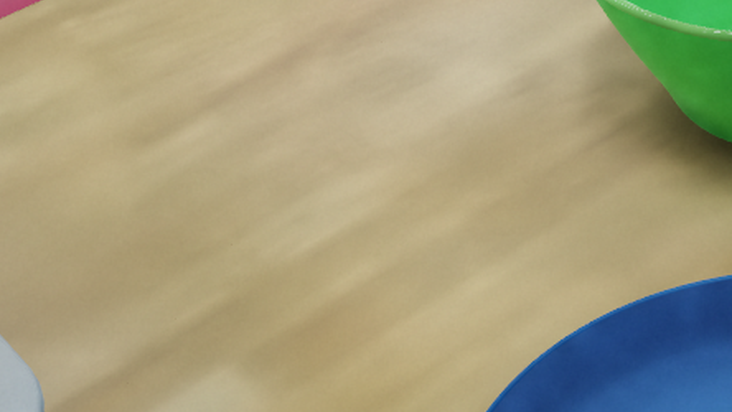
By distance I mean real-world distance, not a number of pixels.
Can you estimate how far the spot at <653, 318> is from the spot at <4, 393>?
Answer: 204 mm
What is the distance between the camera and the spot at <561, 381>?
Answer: 406 mm
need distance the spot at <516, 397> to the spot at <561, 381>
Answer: 17 mm
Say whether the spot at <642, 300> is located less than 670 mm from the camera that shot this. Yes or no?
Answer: yes
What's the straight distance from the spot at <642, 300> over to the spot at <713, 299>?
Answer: 21 mm
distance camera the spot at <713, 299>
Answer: 415 mm
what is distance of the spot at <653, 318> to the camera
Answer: 415 mm
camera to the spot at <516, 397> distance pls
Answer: 396 mm
